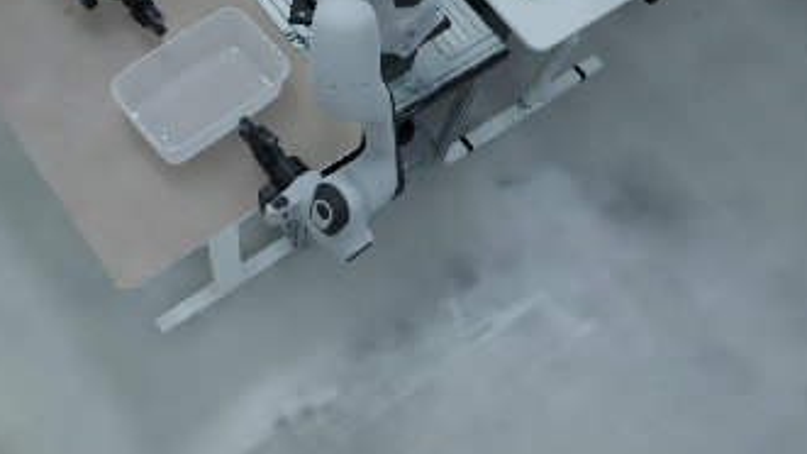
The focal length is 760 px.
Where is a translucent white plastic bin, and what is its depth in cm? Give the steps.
Position in the image: (220, 52)
Edge pixels: (136, 127), (269, 39)
Span in the image = √((269 - 136)² + (127 - 39)²) = 159 px
Real span ≈ 33.3 cm
Distance from the camera = focal length × real span / span in the image = 760 × 33.3 / 159 = 159.2 cm
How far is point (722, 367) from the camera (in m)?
2.47
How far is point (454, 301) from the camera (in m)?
2.46
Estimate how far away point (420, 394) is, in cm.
234.7
